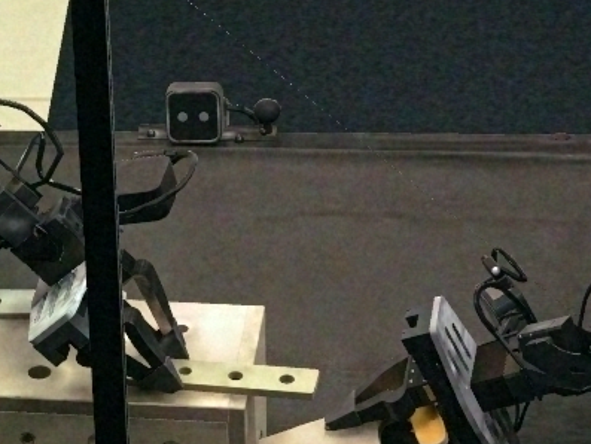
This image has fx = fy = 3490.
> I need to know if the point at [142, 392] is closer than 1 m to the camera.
no
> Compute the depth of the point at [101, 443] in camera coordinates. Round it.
approx. 2.2 m
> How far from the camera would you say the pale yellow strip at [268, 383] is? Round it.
approx. 2.4 m
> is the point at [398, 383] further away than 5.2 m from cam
no
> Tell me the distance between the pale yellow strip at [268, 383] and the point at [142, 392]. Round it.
approx. 0.1 m
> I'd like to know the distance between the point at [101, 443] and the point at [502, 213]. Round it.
approx. 0.7 m
